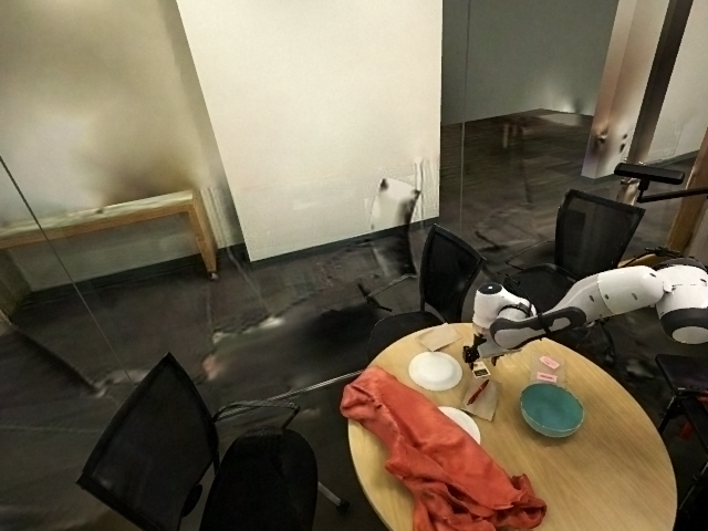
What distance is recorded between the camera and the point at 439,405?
4.028 ft

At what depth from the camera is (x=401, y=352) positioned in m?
1.455

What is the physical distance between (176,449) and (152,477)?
0.127m

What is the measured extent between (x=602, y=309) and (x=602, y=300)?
0.025 meters

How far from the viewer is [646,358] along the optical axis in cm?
221.0

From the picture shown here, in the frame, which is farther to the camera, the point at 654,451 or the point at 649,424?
the point at 649,424

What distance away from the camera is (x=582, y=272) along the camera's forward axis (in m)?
2.252

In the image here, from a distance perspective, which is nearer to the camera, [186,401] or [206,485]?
[186,401]

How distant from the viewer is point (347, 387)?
4.140 feet

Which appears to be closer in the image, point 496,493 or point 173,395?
point 496,493

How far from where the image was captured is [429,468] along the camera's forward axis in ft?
3.166

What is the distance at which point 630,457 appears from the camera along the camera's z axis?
3.357 ft

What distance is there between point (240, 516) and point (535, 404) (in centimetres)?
104.8

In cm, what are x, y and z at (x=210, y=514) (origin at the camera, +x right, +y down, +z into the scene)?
(-49.5, 86.2, 127.7)

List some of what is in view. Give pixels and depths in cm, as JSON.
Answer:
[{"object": "red cloth", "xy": [478, 489], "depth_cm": 93.8}, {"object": "white plate", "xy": [424, 373], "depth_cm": 133.7}, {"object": "teal bowl", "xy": [561, 414], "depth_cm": 114.9}, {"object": "beige paper", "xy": [429, 339], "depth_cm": 149.7}, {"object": "chair", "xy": [266, 461], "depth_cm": 137.3}]

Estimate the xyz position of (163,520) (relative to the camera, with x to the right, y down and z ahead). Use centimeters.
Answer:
(-59.5, 79.4, 115.2)

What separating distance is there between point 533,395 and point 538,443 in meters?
0.153

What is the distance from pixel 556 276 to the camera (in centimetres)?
222.7
